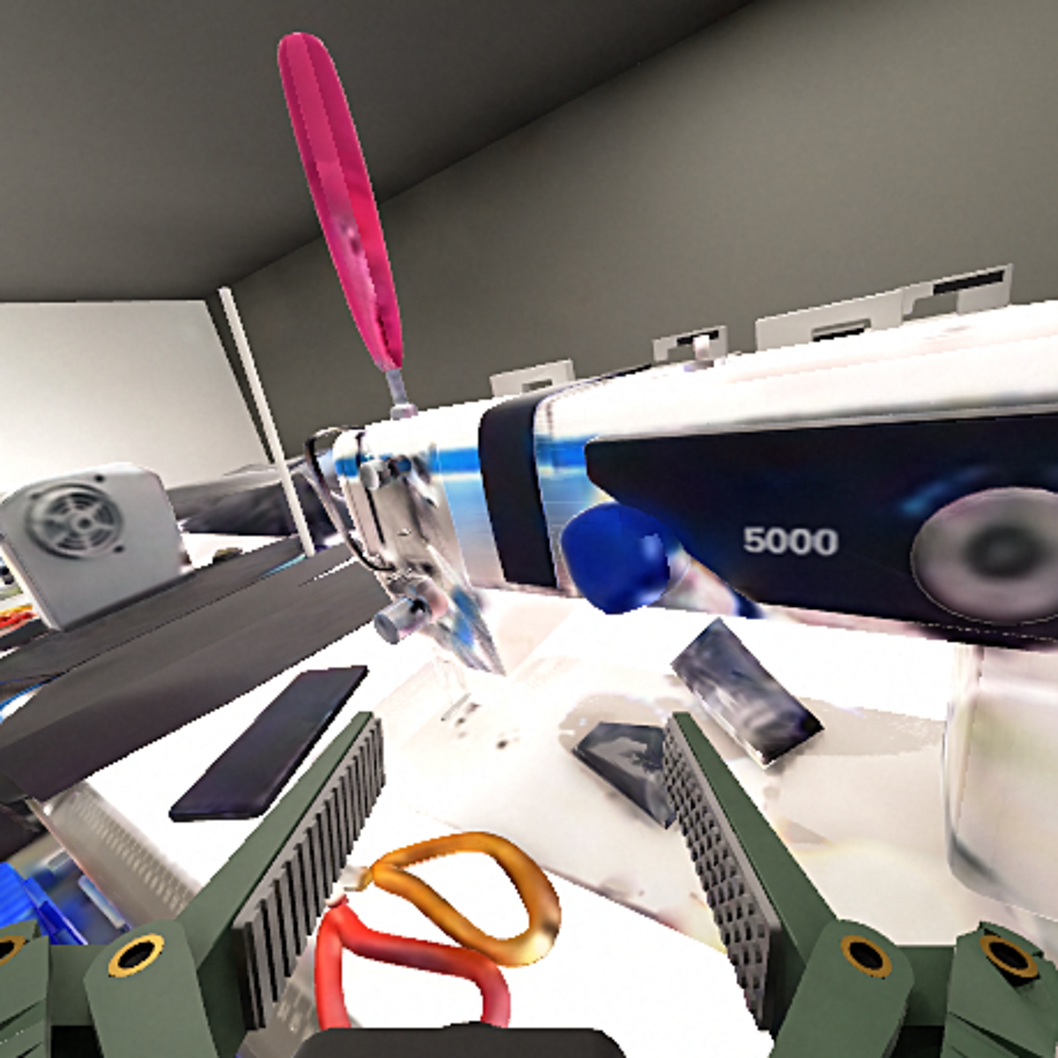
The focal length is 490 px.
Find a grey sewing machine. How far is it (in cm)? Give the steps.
Pixel: (82, 530)
Opposite edges: (46, 476), (80, 628)
Span in pixels = √((80 − 46)² + (628 − 476)²) = 156 px
True span ≈ 21.8 cm
Depth = focal length × true span ÷ span in pixels = 490 × 21.8 ÷ 156 = 68.5 cm
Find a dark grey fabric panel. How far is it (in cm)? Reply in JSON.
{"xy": [109, 738], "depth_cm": 44.9}
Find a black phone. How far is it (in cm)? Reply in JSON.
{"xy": [255, 768], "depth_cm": 37.0}
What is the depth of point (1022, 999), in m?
0.07
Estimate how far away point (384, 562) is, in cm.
31.9
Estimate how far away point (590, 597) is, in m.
0.21
